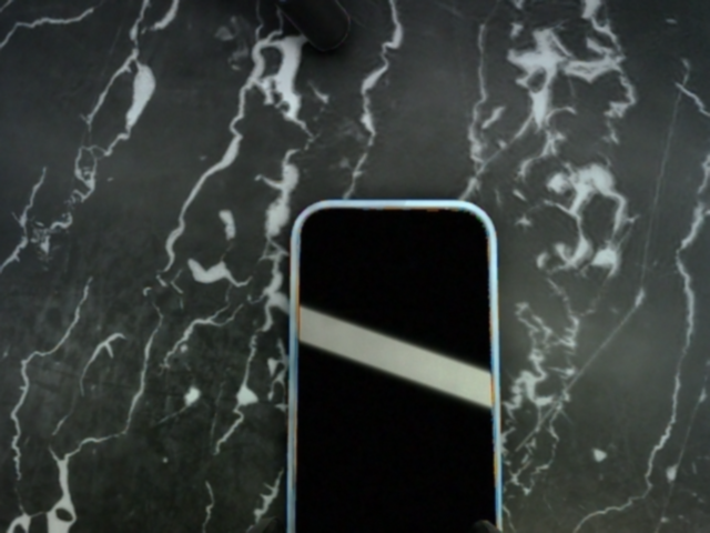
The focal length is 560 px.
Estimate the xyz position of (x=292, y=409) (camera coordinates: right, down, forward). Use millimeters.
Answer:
(-22, 51, 198)

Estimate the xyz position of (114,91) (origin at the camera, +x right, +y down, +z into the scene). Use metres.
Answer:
(-0.097, -0.071, 0.226)

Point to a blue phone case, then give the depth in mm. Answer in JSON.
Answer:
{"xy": [315, 205], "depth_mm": 205}

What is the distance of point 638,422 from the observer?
0.209m

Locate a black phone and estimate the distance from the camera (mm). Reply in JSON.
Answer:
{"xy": [358, 424], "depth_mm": 194}

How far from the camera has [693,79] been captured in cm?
21.8

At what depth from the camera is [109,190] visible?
22.3 cm

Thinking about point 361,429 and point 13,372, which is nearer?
point 361,429

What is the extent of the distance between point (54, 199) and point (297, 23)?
118mm

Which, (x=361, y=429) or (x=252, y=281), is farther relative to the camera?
(x=252, y=281)

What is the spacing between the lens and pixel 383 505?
191mm

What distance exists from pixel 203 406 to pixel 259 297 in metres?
0.047

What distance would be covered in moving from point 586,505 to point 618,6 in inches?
7.63

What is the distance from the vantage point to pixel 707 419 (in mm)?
208

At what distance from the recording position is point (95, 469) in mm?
214

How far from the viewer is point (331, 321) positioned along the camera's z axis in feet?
0.652

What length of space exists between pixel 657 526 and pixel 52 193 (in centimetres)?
26.5

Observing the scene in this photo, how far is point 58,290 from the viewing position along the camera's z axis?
0.722 ft
